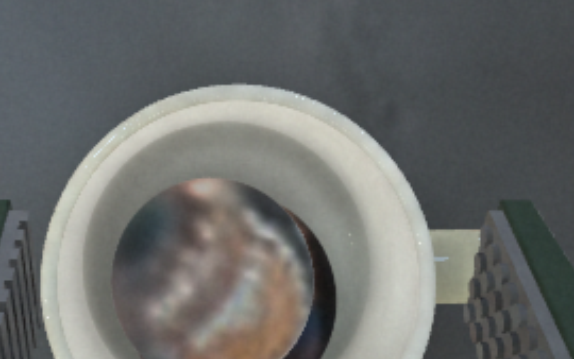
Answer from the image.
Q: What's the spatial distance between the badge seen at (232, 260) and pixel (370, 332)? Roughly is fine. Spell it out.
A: four centimetres
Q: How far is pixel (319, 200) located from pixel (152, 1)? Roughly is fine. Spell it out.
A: eight centimetres
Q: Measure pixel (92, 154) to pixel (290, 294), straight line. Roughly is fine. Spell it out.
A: nine centimetres
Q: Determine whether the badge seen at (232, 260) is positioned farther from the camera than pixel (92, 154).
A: yes
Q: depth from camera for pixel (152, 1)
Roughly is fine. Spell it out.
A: twenty-seven centimetres
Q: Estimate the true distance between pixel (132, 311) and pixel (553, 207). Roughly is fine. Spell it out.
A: thirteen centimetres
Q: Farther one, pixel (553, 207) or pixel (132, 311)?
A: pixel (553, 207)
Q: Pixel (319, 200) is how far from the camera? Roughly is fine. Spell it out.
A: twenty-seven centimetres
